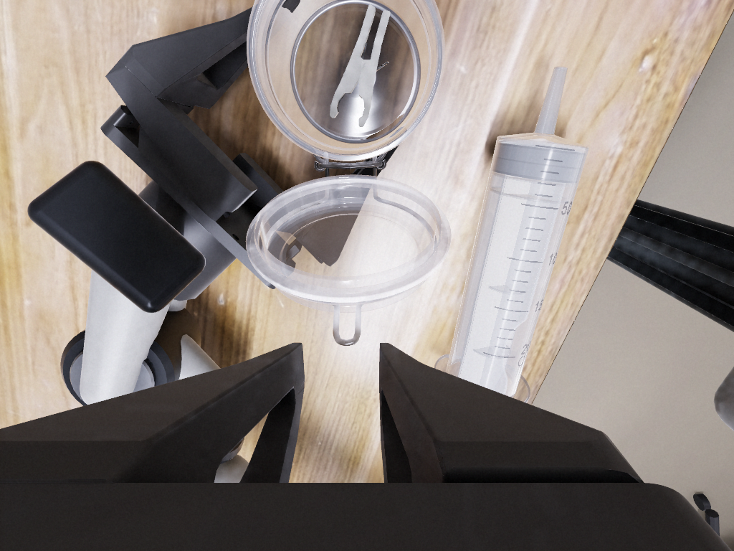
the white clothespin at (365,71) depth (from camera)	21.5 cm
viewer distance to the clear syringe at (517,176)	21.1 cm
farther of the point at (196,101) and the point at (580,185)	the point at (580,185)
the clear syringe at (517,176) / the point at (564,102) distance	6.9 cm
